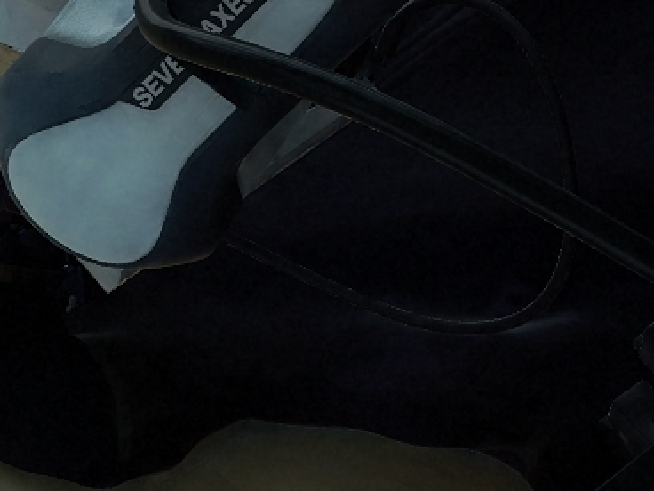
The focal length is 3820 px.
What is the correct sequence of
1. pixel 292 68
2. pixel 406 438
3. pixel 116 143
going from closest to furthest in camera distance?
pixel 292 68, pixel 116 143, pixel 406 438

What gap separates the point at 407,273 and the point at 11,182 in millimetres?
360

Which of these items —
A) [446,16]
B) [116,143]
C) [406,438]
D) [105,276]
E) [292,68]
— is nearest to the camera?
[292,68]

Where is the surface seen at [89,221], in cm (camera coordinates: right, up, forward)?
(-8.5, 0.9, 137.5)

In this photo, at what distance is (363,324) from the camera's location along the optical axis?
1.68m

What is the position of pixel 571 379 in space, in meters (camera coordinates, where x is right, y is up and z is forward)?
(0.106, -0.058, 1.658)

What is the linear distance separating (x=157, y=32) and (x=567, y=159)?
11.01 inches

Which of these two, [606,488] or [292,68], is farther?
[606,488]

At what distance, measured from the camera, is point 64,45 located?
136.8 centimetres

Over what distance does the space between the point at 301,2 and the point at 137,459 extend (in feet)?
1.40

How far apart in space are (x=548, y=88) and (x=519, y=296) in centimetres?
25.8

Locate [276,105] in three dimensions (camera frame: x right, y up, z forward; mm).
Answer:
(-17, 47, 1302)

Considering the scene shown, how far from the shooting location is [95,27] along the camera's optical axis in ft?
4.49

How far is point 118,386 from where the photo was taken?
5.393 ft

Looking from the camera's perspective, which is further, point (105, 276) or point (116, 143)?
point (105, 276)

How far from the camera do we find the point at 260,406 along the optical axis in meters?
1.67

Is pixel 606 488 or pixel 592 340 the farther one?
pixel 592 340

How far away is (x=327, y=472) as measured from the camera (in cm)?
169.5

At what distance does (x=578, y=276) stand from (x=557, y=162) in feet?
0.19

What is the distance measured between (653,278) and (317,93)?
0.400 feet

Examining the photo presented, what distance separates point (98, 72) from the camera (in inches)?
52.55

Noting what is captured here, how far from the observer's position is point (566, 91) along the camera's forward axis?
177.3 cm

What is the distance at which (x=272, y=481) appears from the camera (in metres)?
1.69
